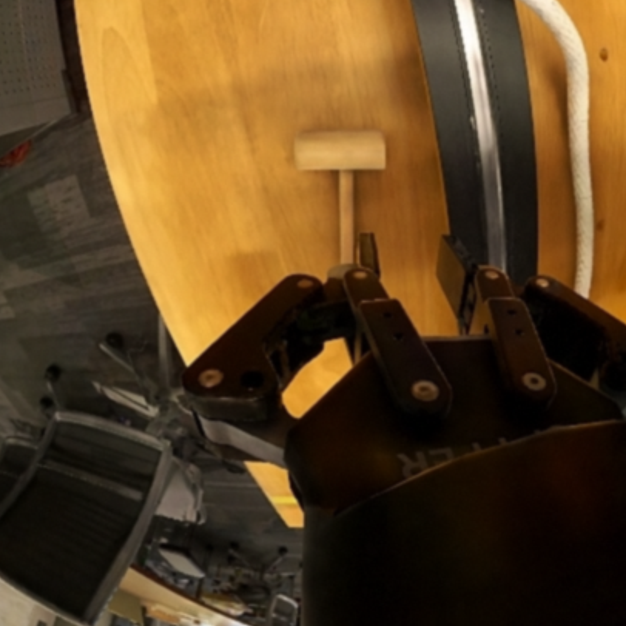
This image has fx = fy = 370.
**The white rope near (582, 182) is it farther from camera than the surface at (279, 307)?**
Yes.

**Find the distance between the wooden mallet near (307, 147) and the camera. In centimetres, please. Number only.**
23.7

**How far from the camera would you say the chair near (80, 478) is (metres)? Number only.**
0.917

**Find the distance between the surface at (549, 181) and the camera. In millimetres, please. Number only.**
255

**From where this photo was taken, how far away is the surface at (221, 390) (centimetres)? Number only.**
8.1

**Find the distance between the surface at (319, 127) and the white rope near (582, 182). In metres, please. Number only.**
0.222

